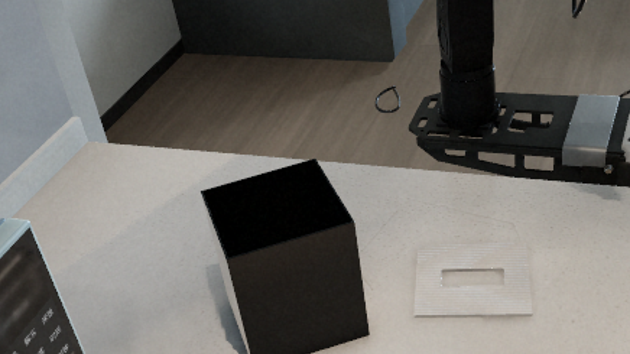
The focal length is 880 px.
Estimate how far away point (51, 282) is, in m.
0.73
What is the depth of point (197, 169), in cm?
126.8
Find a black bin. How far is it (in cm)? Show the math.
Position in the image: (318, 283)
Opposite edges: (266, 171), (317, 350)
Size in pixels = sqrt((317 - 266)^2 + (350 - 171)^2) = 186 px
Physical size: about 19.8 cm
Depth = focal length * physical size / size in pixels = 880 * 19.8 / 186 = 93.7 cm
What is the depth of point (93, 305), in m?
1.06
